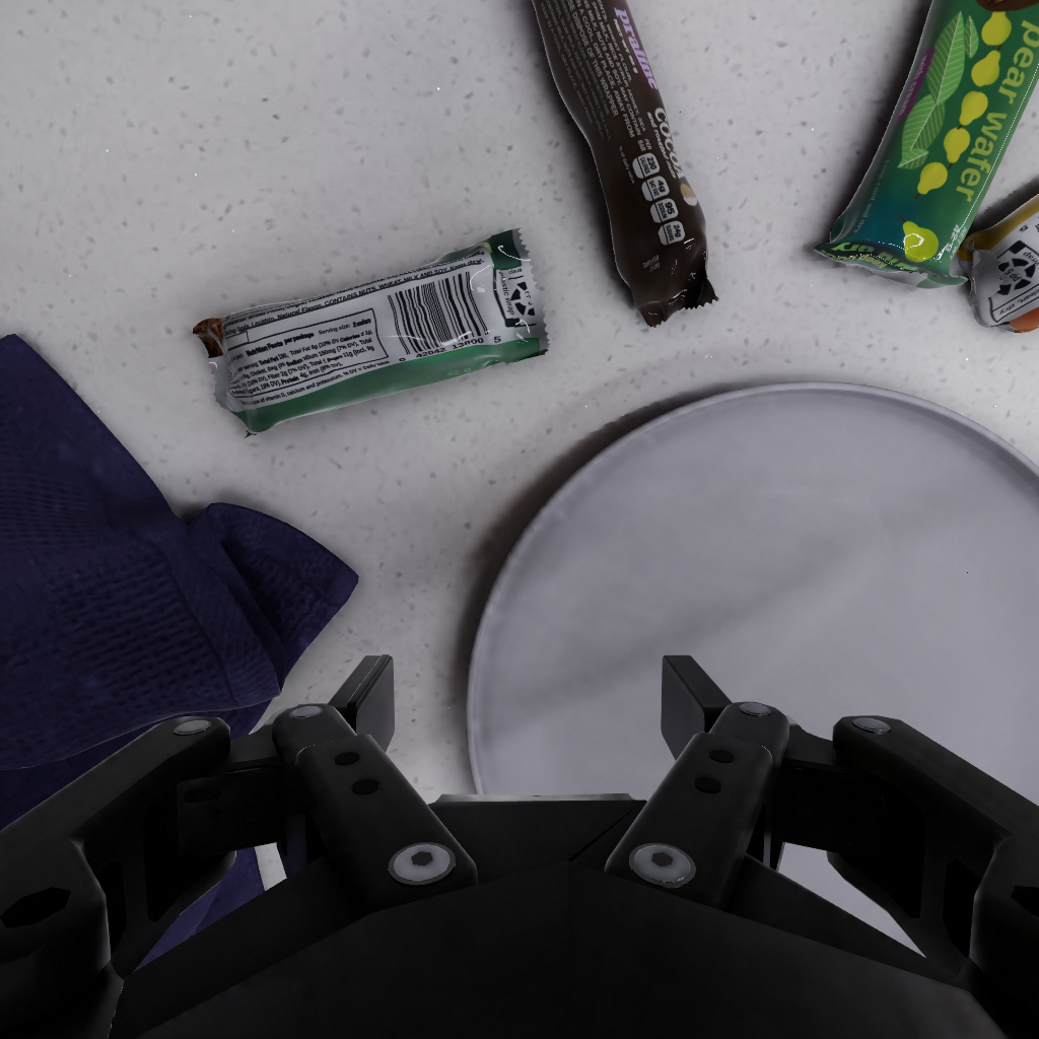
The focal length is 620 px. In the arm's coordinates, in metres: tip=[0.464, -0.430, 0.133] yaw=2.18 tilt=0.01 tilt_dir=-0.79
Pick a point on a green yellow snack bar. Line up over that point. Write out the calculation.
Green yellow snack bar: at (976, 57)
Going straight down, the gripper lands at: (527, 605)
Offset right in the image ≈ 0.157 m
Offset up in the image ≈ 0.203 m
Image right, in the arm's axes = (cos(yaw), sin(yaw)) = (cos(2.18), sin(2.18)) = (-0.572, 0.820)
Image up, in the arm's axes = (-sin(yaw), cos(yaw)) = (-0.820, -0.572)
Move = offset right × image right + offset up × image up = 0.157 × (-0.572, 0.820) + 0.203 × (-0.820, -0.572) = (-0.256, 0.013) m
Goal = tip + move = (0.464, -0.430) + (-0.256, 0.013) = (0.208, -0.417) m
Distance to move = √((-0.256)² + 0.013²) = 0.256 m
Lined up before the move (within 0.02 m)? 0.256 ≥ 0.02, so no
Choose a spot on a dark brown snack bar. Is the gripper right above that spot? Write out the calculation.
Dark brown snack bar: at (646, 228)
Going straight down, the gripper lands at: (527, 605)
Offset right in the image ≈ 0.042 m
Offset up in the image ≈ 0.143 m
Image right, in the arm's axes = (cos(yaw), sin(yaw)) = (cos(2.18), sin(2.18)) = (-0.572, 0.820)
Image up, in the arm's axes = (-sin(yaw), cos(yaw)) = (-0.820, -0.572)
Move = offset right × image right + offset up × image up = 0.042 × (-0.572, 0.820) + 0.143 × (-0.820, -0.572) = (-0.141, -0.047) m
Goal = tip + move = (0.464, -0.430) + (-0.141, -0.047) = (0.323, -0.477) m
Distance to move = √((-0.141)² + (-0.047)²) = 0.149 m
Lined up (within 0.02 m)? 0.149 ≥ 0.02, so no
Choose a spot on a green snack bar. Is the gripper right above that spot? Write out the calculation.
Green snack bar: at (468, 328)
Going straight down, the gripper lands at: (527, 605)
Offset right in the image ≈ -0.022 m
Offset up in the image ≈ 0.108 m
Image right, in the arm's axes = (cos(yaw), sin(yaw)) = (cos(2.18), sin(2.18)) = (-0.572, 0.820)
Image up, in the arm's axes = (-sin(yaw), cos(yaw)) = (-0.820, -0.572)
Move = offset right × image right + offset up × image up = -0.022 × (-0.572, 0.820) + 0.108 × (-0.820, -0.572) = (-0.076, -0.080) m
Goal = tip + move = (0.464, -0.430) + (-0.076, -0.080) = (0.388, -0.510) m
Distance to move = √((-0.076)² + (-0.080)²) = 0.110 m
Lined up (within 0.02 m)? 0.110 ≥ 0.02, so no
